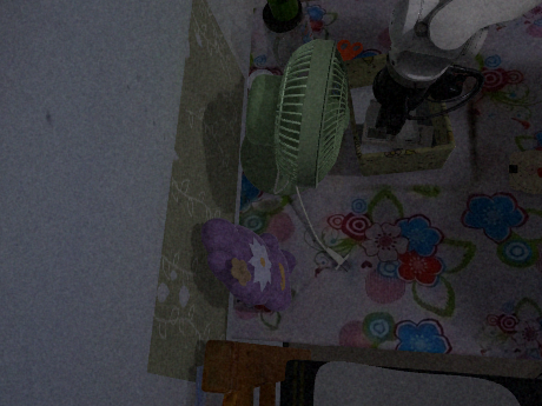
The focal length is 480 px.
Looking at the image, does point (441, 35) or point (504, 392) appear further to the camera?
point (504, 392)

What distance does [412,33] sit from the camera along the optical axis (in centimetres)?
58.6

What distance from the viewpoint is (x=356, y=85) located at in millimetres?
979

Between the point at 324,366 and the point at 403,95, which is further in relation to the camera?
the point at 324,366

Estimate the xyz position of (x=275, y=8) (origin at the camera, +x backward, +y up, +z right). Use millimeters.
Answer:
(-874, 357, 8)

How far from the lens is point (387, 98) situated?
0.737m

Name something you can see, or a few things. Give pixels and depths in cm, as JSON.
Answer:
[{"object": "light green desk fan", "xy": [291, 118], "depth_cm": 69.8}, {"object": "small green cup", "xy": [278, 1], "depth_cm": 91.9}, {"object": "purple plush toy", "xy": [266, 273], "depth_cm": 77.9}, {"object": "cream cartoon compact", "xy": [529, 173], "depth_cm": 86.6}]

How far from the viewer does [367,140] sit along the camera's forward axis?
0.930m

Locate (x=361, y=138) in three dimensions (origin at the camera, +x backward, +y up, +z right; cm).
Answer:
(-95.5, 12.7, 17.4)

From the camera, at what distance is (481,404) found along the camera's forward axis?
0.951 meters

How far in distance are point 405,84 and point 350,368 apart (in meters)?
0.610

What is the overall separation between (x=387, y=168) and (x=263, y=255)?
0.291m

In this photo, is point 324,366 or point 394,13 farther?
point 324,366

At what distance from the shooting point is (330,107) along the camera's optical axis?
0.718 metres

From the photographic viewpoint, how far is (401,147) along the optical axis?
926 millimetres

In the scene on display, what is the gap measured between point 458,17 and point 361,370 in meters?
0.719

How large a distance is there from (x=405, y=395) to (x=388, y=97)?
1.941ft

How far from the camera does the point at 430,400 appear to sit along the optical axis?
97.4cm
